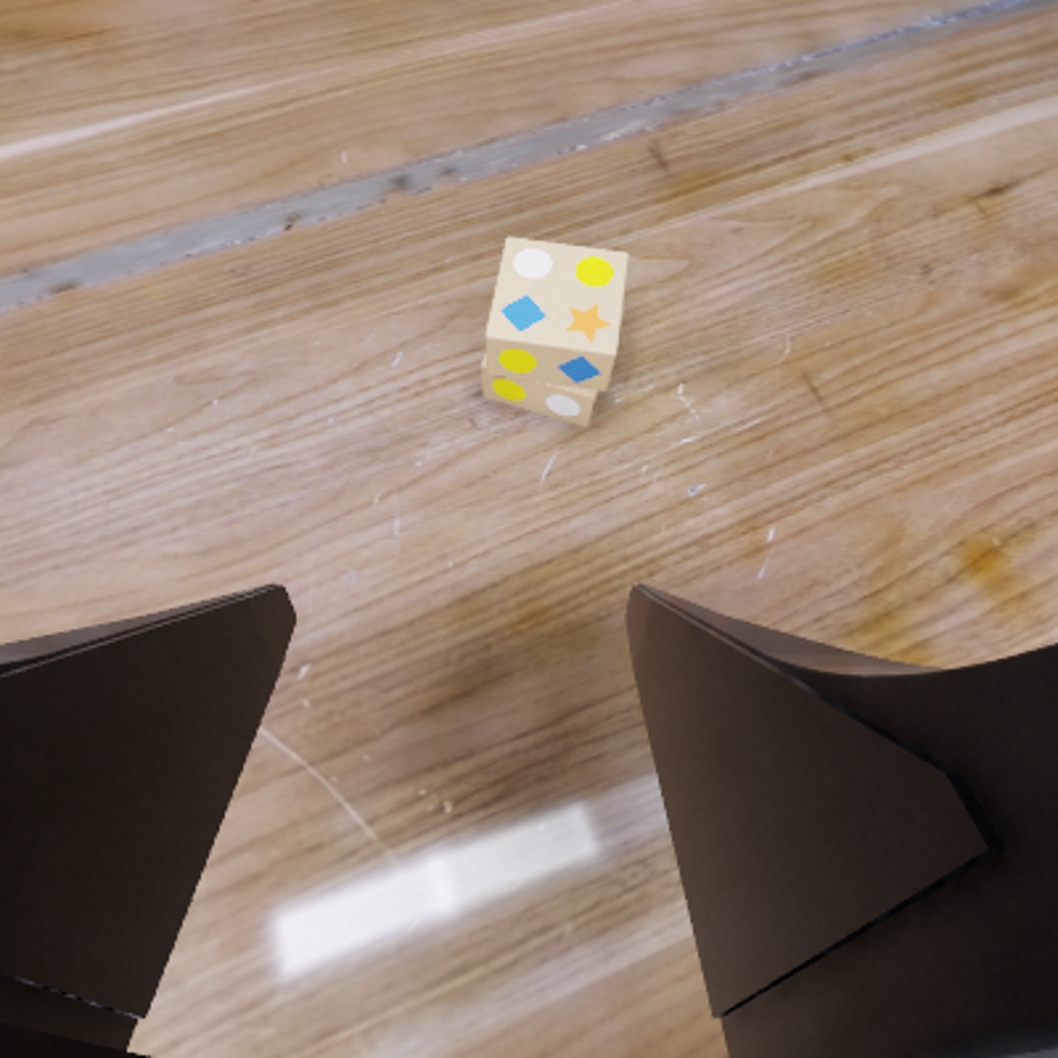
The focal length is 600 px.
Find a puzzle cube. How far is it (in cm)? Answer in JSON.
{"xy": [546, 316], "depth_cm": 22.8}
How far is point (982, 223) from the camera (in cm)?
31.3
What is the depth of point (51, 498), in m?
0.253
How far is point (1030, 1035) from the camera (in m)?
0.034
